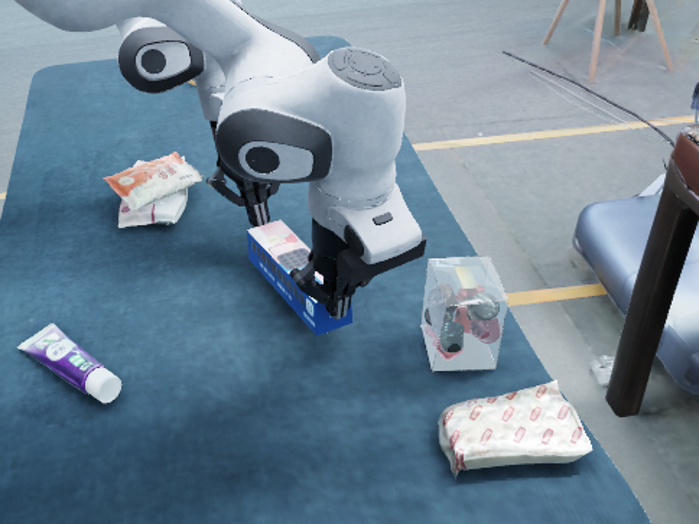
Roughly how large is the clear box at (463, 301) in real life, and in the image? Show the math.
Actual span: about 13.8 cm
Edge pixels: (461, 257), (467, 370)
Span in pixels = sqrt((467 - 461)^2 + (370 - 257)^2) = 113 px
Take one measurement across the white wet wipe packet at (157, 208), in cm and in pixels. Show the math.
Actual span: about 10.7 cm
Edge pixels: (118, 215), (186, 204)
Span in pixels = sqrt((186 - 118)^2 + (215 - 204)^2) = 69 px
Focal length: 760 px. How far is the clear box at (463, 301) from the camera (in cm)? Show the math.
Distance = focal length * actual span / span in pixels = 760 * 13.8 / 113 = 92.8 cm
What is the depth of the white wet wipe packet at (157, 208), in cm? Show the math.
Distance = focal length * actual span / span in pixels = 760 * 10.7 / 69 = 117.9 cm
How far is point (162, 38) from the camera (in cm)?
97.4
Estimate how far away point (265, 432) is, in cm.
86.8
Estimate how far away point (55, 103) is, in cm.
155.7
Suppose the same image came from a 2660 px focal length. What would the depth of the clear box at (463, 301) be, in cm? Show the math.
Distance = focal length * actual span / span in pixels = 2660 * 13.8 / 113 = 324.8 cm
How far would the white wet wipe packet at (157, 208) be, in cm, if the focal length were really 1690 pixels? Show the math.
Distance = focal length * actual span / span in pixels = 1690 * 10.7 / 69 = 262.1 cm
